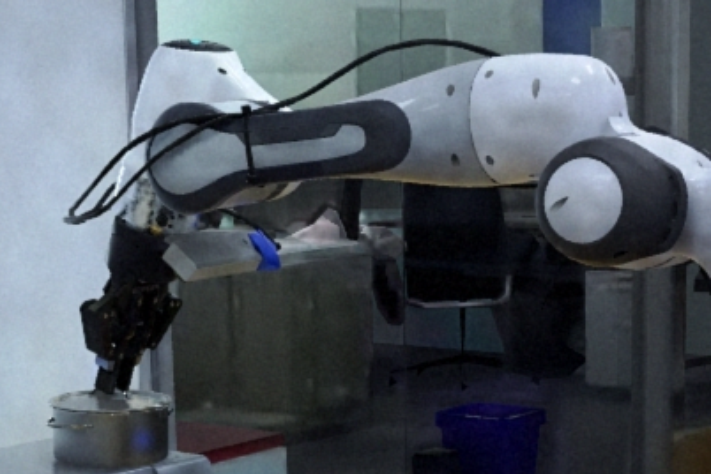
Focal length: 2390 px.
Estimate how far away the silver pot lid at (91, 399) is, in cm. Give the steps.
Real size ≈ 12.3 cm
Edges: (48, 399), (171, 399)
Apparent size = 171 − 48 = 123 px
Depth = focal length × real size / apparent size = 2390 × 12.3 / 123 = 239.0 cm
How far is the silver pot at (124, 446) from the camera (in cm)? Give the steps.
Real size ≈ 11.3 cm
Edges: (53, 437), (167, 435)
Apparent size = √((167 − 53)² + (437 − 435)²) = 114 px
Depth = focal length × real size / apparent size = 2390 × 11.3 / 114 = 236.9 cm
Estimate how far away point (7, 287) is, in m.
2.617
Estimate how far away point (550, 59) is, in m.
2.007
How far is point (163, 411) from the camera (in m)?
2.358
